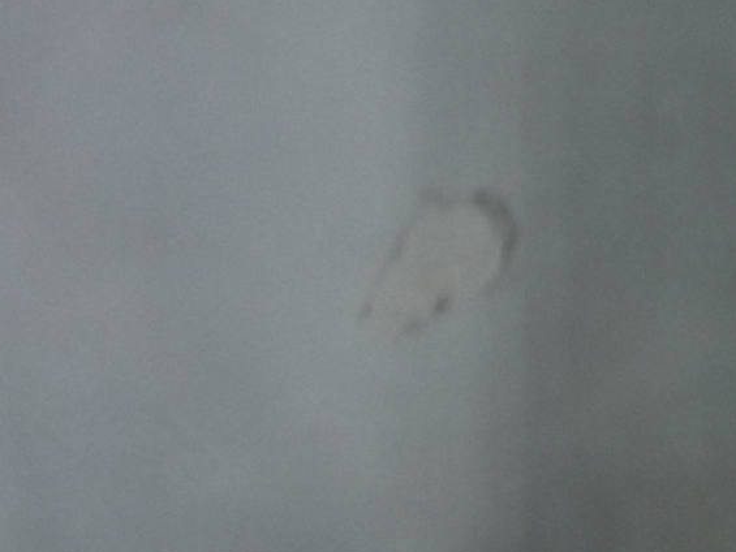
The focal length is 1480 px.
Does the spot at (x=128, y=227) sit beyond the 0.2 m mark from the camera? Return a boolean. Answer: False
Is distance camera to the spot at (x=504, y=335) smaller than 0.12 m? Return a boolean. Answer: True
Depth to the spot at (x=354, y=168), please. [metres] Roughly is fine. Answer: 0.09 m.
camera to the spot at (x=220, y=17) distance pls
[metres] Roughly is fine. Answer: 0.08 m.
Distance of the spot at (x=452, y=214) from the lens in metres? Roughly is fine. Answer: 0.09 m.
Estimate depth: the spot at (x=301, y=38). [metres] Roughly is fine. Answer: 0.08 m.
